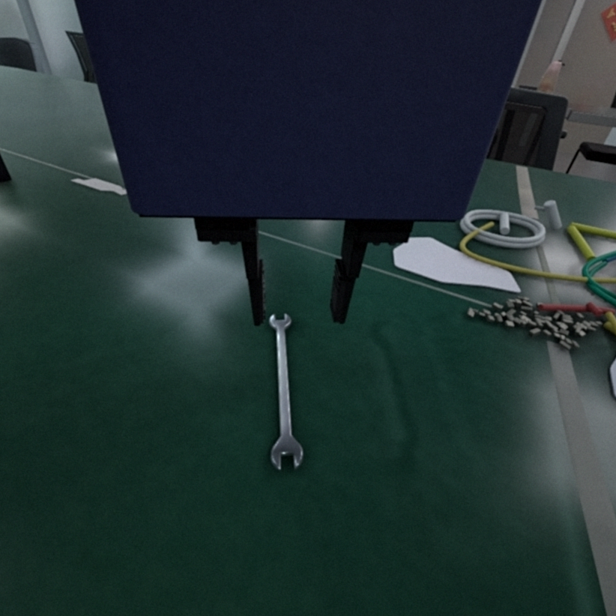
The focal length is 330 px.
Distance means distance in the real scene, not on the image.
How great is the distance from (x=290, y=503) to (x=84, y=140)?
0.73 m

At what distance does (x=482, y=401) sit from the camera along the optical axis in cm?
21.7

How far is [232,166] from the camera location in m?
0.12

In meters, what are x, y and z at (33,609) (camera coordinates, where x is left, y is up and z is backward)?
(0.102, -0.111, -0.138)

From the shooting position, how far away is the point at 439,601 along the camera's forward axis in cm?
14.3

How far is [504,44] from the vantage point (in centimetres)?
10.4

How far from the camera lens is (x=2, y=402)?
0.20 metres

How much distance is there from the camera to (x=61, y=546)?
0.498 feet

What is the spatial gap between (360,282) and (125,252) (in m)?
0.23

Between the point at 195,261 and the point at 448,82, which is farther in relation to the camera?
the point at 195,261

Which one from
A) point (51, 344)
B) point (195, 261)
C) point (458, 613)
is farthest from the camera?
point (195, 261)

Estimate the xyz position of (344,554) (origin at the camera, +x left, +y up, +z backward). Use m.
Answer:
(-0.016, -0.106, -0.154)

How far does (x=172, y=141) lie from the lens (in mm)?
116

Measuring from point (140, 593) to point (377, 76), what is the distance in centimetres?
21.2

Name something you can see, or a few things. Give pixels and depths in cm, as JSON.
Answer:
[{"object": "silver wrench", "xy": [279, 449], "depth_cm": 18.2}, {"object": "white coiled cable", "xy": [530, 224], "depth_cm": 42.3}, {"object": "white paper scrap", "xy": [435, 258], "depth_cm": 34.9}]

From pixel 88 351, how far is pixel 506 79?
273 millimetres

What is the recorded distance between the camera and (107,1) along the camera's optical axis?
0.09m

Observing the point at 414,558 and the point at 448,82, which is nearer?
the point at 448,82
